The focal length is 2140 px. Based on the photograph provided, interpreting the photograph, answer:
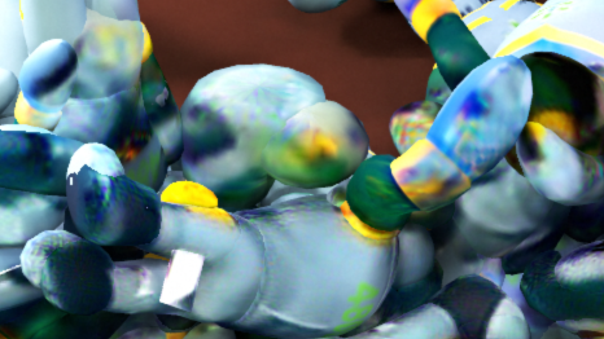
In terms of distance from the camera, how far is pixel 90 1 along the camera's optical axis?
1.06 metres

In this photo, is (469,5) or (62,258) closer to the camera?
(62,258)

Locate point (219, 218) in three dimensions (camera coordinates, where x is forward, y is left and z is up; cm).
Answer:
(104.1, 4.0, -2.4)

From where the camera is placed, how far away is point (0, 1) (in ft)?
3.70

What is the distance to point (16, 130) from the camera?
104.8 centimetres

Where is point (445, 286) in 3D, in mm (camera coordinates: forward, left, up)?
(1134, -75, -62)

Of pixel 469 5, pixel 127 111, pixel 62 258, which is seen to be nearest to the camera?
pixel 62 258

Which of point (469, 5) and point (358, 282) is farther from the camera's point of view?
point (469, 5)

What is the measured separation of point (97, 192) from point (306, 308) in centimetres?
14.3

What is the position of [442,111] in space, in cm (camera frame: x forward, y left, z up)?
(102.4, -6.7, 2.8)

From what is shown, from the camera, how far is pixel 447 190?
39.84 inches

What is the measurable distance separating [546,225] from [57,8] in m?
0.31

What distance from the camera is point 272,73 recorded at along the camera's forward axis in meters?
1.12

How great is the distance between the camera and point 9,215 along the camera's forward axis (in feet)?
3.39

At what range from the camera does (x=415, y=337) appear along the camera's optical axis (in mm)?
1112

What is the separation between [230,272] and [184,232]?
0.04 metres

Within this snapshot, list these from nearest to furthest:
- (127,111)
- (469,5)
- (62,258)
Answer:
(62,258) < (127,111) < (469,5)

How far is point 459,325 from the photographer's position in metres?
1.12

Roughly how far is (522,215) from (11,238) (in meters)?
0.28

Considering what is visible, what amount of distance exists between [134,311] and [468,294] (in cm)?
19.0

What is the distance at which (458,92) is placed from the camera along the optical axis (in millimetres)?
1022

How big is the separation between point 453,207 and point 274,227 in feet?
0.43

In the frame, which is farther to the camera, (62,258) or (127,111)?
(127,111)
